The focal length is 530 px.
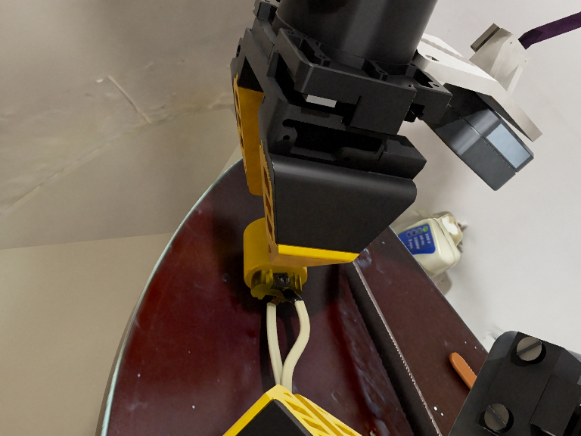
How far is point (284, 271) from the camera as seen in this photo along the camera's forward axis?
0.848 ft

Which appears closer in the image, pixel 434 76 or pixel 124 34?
pixel 434 76

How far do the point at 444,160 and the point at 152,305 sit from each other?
1.379ft

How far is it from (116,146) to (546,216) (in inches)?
21.51

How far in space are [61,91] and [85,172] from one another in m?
0.16

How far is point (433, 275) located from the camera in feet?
1.80

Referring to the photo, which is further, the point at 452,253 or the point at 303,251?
the point at 452,253

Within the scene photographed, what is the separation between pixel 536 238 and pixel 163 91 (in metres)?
0.47

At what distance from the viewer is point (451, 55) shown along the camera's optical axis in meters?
0.22

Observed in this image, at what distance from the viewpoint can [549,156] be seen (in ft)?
1.62

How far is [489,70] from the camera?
0.24 m

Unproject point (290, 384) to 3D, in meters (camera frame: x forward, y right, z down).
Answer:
(0.219, 0.000, 0.069)

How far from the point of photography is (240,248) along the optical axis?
28.5 cm

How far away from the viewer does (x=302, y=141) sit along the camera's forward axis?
19.2 centimetres

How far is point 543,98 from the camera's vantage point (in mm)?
492

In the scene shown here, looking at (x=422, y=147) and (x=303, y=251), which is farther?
(x=422, y=147)

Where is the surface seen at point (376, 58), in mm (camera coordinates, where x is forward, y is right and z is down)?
(193, 31, -58)
